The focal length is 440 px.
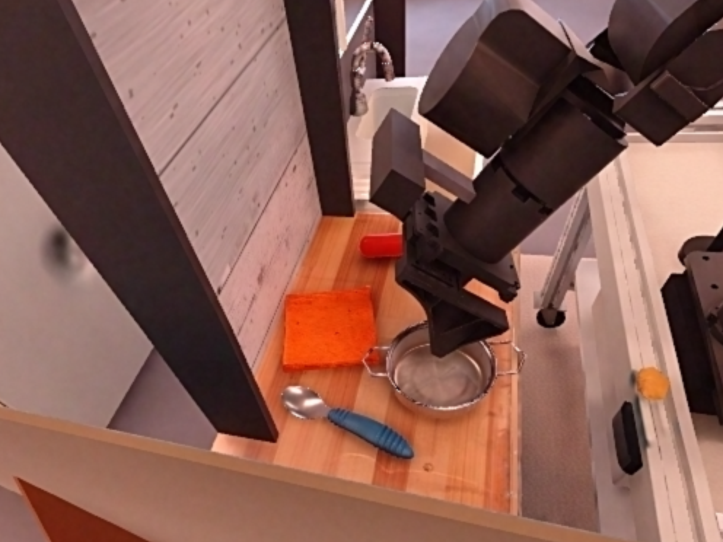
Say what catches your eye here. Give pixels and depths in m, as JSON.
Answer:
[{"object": "orange folded cloth", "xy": [324, 316], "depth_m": 0.467}, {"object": "silver metal pan", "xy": [419, 364], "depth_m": 0.423}, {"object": "spoon", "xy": [362, 424], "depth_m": 0.361}]

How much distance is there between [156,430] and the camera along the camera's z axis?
933mm

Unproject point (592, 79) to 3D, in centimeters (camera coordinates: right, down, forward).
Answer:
(11.7, -9.1, 26.6)

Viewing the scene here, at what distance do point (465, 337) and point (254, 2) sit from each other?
326mm

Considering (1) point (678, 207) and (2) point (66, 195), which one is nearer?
(2) point (66, 195)

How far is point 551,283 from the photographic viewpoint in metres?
0.973

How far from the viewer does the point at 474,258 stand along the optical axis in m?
0.333

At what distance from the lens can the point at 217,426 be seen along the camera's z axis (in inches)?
14.58

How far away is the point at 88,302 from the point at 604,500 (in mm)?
997

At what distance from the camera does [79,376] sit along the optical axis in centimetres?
83.2

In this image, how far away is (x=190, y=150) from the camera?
1.016 feet

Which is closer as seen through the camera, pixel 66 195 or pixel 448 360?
pixel 66 195

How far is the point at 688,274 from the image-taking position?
0.483 m

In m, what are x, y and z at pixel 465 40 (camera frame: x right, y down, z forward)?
(0.053, -0.118, 0.277)

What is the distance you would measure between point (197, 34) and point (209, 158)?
76mm

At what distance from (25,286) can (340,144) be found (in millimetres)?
629

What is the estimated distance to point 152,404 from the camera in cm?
98.7
